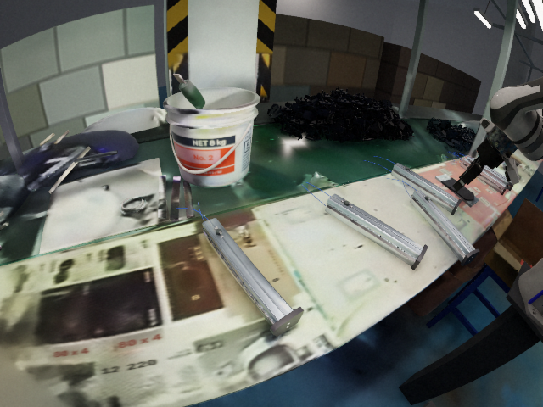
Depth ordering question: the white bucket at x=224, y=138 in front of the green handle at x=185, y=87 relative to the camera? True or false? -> false
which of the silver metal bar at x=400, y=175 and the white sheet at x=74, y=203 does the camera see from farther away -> the silver metal bar
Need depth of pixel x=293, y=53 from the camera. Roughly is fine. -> 177cm
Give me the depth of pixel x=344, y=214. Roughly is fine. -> 50cm
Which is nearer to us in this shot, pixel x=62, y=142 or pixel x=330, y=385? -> pixel x=62, y=142
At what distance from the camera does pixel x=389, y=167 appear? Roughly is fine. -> 76cm
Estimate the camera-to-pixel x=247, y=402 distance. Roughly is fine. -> 74cm
